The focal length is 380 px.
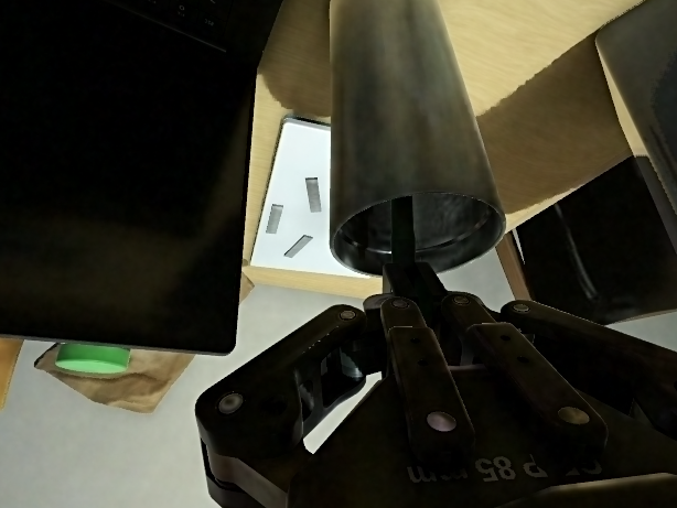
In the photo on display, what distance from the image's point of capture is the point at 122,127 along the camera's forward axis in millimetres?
207

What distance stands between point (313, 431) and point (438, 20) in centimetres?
57.9

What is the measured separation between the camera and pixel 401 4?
0.672 ft

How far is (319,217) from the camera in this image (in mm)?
475

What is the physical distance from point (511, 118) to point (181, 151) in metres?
0.297

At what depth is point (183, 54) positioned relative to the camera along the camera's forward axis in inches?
10.27

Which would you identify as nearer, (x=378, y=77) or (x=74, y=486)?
(x=378, y=77)

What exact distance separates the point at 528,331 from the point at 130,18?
30.0cm

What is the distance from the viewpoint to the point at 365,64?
189 mm

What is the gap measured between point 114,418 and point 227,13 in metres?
0.507

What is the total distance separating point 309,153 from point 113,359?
0.269 m

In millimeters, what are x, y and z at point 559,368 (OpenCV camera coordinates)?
(70, 36, 120)

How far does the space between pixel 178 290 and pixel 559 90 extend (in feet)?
1.141

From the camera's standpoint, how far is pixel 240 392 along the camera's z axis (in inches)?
3.35

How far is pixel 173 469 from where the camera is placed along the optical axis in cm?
50.7

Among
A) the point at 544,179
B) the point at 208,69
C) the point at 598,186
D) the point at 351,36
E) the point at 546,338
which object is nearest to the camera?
the point at 546,338

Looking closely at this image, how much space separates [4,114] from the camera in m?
0.180

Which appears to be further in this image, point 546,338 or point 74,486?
point 74,486

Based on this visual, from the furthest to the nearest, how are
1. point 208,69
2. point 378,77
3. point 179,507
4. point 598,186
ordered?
point 598,186 > point 179,507 > point 208,69 > point 378,77

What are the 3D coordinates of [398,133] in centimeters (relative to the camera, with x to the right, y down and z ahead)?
(2.5, -5.0, 15.9)

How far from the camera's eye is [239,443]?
0.077m

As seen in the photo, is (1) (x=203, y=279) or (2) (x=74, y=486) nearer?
(1) (x=203, y=279)

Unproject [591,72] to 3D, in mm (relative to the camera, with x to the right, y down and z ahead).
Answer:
(210, -151, 317)
